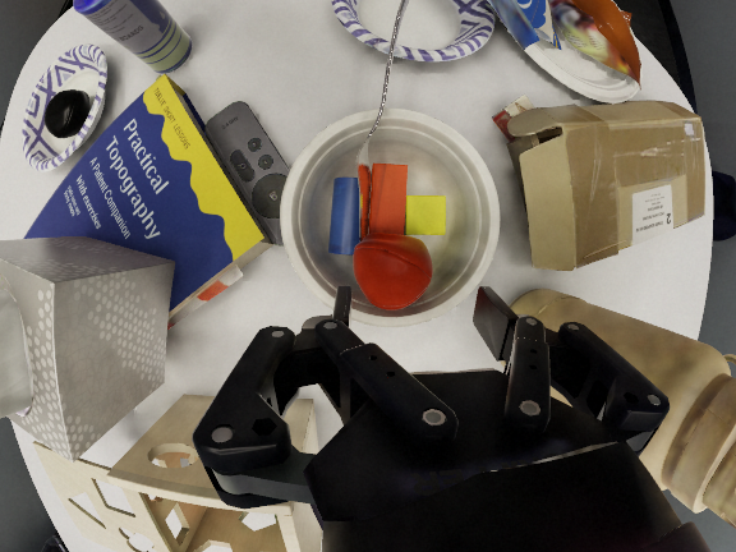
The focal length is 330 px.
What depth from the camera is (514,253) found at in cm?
29.0

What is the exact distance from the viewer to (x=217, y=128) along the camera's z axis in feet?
0.834

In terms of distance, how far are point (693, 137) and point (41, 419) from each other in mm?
604

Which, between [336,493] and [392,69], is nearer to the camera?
[336,493]

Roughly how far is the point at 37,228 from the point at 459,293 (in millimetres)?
413

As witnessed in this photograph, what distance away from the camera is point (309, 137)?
0.268 m

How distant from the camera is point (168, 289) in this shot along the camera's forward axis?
226mm

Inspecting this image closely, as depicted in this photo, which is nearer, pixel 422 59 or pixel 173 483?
pixel 173 483

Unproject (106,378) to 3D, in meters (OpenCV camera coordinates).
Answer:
(-0.164, 0.063, 0.153)

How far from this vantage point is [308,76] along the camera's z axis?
260 millimetres

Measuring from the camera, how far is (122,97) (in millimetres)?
248

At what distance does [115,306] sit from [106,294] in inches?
0.53

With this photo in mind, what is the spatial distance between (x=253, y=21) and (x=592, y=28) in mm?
345

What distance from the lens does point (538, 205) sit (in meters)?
0.228

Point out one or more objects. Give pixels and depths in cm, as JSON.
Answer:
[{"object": "silver tissue box", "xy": [74, 341], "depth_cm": 12.2}, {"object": "utensil", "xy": [366, 176], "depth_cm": 22.8}, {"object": "blue textbook", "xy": [132, 176], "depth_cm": 22.0}, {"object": "purple spray bottle", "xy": [150, 36], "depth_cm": 18.3}, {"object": "cardboard package", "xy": [617, 191], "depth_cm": 22.3}, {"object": "red toy", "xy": [380, 279], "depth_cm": 21.2}]

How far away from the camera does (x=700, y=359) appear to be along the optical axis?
3.94 inches

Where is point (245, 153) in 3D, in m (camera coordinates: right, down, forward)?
(-0.105, -0.106, 0.259)

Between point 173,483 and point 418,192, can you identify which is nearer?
point 173,483
